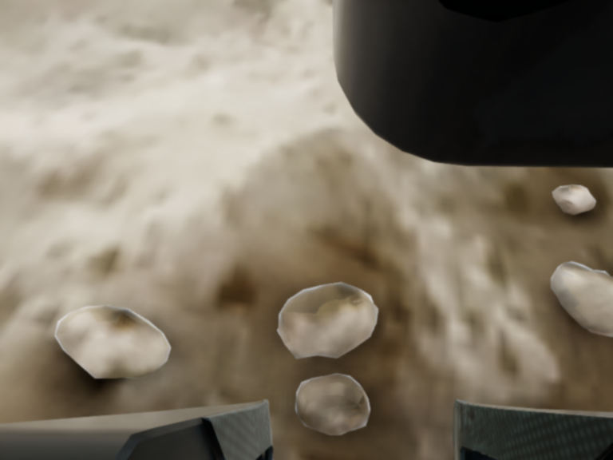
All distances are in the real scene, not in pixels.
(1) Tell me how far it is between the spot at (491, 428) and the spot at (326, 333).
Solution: I get 42 mm.
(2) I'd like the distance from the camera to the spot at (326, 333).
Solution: About 107 mm from the camera.
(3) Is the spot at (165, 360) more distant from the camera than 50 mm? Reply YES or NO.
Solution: YES.
